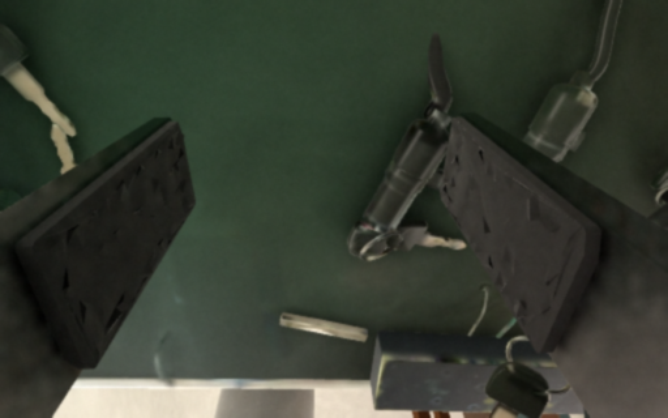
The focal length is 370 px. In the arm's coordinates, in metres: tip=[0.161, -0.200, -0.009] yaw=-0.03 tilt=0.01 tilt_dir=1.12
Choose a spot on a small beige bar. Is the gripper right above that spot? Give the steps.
Small beige bar: pixel (339, 331)
Going straight down, the gripper lands at: (318, 92)
Offset right in the image ≈ 0.009 m
Offset up in the image ≈ -0.147 m
Image right, in the arm's axes = (cos(yaw), sin(yaw)) = (cos(-0.03), sin(-0.03)) = (1.000, -0.030)
Image up, in the arm's axes = (-sin(yaw), cos(yaw)) = (0.030, 1.000)
Move = offset right · image right + offset up · image up = 0.009 · (1.000, -0.030) + (-0.147) · (0.030, 1.000) = (0.005, -0.147) m
New position = tip + move = (0.161, -0.200) + (0.005, -0.147) = (0.166, -0.347) m
Distance to move = √(0.005² + (-0.147)²) = 0.147 m
Lined up (within 0.02 m)? 0.147 ≥ 0.02, so no
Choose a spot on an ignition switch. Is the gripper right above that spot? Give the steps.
Ignition switch: pixel (429, 150)
Going straight down, the gripper lands at: (318, 92)
Offset right in the image ≈ 0.049 m
Offset up in the image ≈ -0.022 m
Image right, in the arm's axes = (cos(yaw), sin(yaw)) = (cos(-0.03), sin(-0.03)) = (1.000, -0.030)
Image up, in the arm's axes = (-sin(yaw), cos(yaw)) = (0.030, 1.000)
Move = offset right · image right + offset up · image up = 0.049 · (1.000, -0.030) + (-0.022) · (0.030, 1.000) = (0.048, -0.023) m
New position = tip + move = (0.161, -0.200) + (0.048, -0.023) = (0.209, -0.223) m
Distance to move = √(0.048² + (-0.023)²) = 0.053 m
Lined up (within 0.02 m)? 0.053 ≥ 0.02, so no
